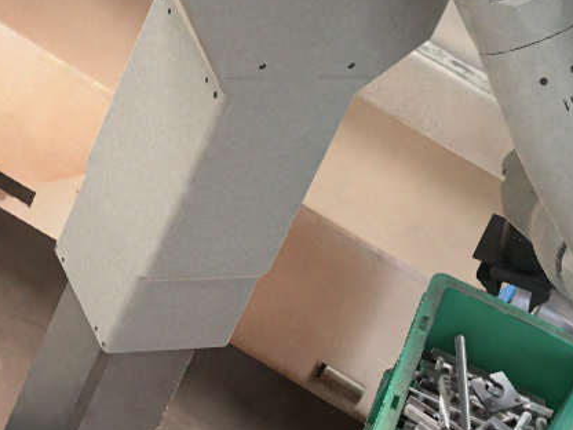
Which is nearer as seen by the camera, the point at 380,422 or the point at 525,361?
the point at 380,422

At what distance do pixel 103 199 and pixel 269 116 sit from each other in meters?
0.270

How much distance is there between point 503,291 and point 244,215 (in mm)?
512

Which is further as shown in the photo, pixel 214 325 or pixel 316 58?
pixel 214 325

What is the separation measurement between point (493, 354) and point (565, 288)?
37.5 centimetres

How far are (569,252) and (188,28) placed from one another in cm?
46.0

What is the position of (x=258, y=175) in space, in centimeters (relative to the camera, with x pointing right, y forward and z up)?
(-2.9, 348.3, 4.1)

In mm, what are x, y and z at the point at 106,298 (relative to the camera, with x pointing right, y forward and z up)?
(-193, 3607, -89)

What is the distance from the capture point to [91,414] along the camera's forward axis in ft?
12.216

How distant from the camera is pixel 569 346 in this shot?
3686mm

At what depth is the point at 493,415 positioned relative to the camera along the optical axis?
3.629 meters

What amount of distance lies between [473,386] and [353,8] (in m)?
0.522

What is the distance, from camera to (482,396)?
12.018ft

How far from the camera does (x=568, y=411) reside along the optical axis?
3.659m

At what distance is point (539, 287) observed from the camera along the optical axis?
147.31 inches

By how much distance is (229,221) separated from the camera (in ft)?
11.546

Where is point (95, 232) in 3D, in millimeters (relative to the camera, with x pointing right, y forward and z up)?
(-206, 3625, -19)

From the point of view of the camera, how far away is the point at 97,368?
3.677 m

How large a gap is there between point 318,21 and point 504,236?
18.98 inches

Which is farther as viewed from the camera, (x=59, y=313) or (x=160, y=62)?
(x=59, y=313)

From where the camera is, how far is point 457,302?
369.2 cm
